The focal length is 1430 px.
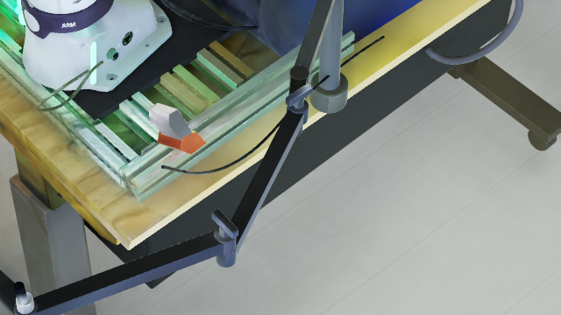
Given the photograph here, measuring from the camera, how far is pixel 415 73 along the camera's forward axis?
2.543 m

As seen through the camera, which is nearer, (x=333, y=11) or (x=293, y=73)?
(x=293, y=73)

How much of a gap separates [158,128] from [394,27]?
0.457 meters

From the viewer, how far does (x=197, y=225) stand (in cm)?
230.6

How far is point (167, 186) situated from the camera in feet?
6.519

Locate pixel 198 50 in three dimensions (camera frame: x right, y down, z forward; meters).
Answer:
(-0.120, -0.157, 2.091)

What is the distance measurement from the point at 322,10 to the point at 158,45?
0.339 metres

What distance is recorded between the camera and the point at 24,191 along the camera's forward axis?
7.392ft

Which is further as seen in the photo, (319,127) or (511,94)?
(511,94)

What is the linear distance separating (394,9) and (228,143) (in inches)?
13.86

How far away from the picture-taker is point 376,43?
2166 mm

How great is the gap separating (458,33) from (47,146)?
2.871 ft

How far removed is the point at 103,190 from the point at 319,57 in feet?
1.169

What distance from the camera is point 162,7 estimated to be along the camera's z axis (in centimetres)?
214.4

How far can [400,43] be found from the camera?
2.167 meters

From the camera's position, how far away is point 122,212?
195.8 centimetres

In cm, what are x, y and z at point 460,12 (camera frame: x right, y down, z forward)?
(27.9, -22.5, 221.0)

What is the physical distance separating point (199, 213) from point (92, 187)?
13.15 inches

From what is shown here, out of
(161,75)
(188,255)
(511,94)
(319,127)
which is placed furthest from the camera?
(511,94)

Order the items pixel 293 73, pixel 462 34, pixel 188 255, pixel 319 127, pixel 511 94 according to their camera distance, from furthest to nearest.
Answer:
pixel 511 94
pixel 462 34
pixel 319 127
pixel 293 73
pixel 188 255

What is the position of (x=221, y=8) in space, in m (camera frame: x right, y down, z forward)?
(-0.091, -0.230, 2.197)

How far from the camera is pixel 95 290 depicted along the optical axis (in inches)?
59.25

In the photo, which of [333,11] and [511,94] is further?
[511,94]
